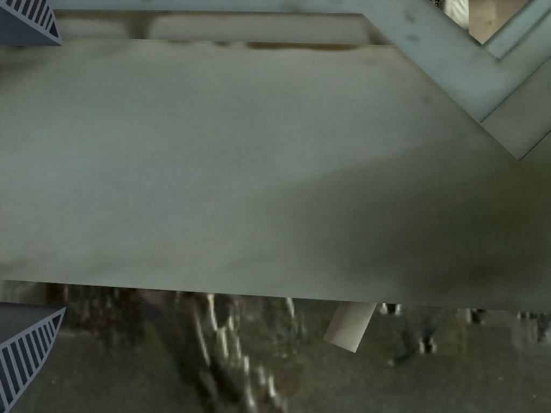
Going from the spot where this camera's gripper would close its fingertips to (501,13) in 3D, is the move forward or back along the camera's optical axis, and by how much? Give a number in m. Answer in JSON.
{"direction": "forward", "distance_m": 0.024}

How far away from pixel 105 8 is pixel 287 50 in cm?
6.6

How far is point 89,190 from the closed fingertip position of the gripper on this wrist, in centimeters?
3.4

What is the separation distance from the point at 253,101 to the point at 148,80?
3.5cm

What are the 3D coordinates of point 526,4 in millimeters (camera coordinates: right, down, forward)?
(83, -67, 161)

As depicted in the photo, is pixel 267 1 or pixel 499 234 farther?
pixel 267 1

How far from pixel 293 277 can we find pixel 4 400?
8.5 cm

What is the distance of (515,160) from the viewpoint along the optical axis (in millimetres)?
146

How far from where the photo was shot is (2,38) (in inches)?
6.01

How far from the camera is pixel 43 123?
0.521 ft

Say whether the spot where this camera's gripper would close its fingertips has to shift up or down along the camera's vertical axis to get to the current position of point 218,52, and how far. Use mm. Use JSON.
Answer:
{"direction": "up", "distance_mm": 39}

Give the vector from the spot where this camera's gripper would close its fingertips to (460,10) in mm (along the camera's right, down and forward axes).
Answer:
(149, -62, 4)

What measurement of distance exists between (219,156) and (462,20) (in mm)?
106

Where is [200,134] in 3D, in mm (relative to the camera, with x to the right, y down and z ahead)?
(-23, -23, 154)

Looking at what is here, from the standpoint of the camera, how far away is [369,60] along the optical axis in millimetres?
156

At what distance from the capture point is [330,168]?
14.9 cm

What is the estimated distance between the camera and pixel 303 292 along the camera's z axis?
142mm

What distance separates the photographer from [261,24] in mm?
162

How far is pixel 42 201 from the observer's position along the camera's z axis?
15.4 cm

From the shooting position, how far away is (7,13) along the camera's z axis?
0.13 meters

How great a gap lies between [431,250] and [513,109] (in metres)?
0.05

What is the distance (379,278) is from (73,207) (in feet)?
0.32

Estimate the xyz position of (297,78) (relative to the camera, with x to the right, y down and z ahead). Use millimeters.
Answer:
(7, -41, 156)
